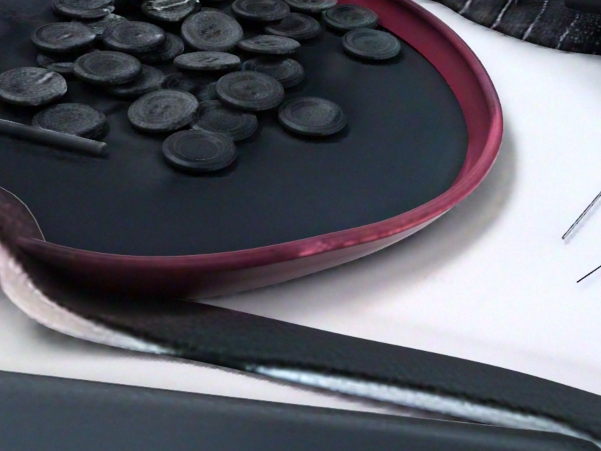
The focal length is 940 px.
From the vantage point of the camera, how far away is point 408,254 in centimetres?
28.4

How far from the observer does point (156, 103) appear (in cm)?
32.7

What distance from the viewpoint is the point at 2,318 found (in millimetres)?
247

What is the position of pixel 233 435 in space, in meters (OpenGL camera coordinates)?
(-0.015, -0.047, -0.211)

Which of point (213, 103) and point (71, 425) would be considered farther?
point (213, 103)

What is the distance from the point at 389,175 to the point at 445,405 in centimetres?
10.4

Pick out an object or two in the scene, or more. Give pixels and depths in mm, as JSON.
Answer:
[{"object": "black strap", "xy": [189, 337], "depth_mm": 242}, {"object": "dark button", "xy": [207, 33], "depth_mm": 373}]

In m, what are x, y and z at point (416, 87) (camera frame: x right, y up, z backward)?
(0.045, 0.054, -0.365)

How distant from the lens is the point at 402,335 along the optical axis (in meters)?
0.256

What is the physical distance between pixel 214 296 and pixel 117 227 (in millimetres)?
39

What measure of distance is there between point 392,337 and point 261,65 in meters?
0.147

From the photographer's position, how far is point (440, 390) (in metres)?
0.234

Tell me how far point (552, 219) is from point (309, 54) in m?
0.126

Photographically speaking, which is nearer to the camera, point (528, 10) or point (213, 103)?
point (213, 103)

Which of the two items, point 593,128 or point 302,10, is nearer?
point 593,128

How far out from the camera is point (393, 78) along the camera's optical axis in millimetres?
369

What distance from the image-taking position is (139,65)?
1.123 ft

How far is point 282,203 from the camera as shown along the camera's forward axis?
0.295m
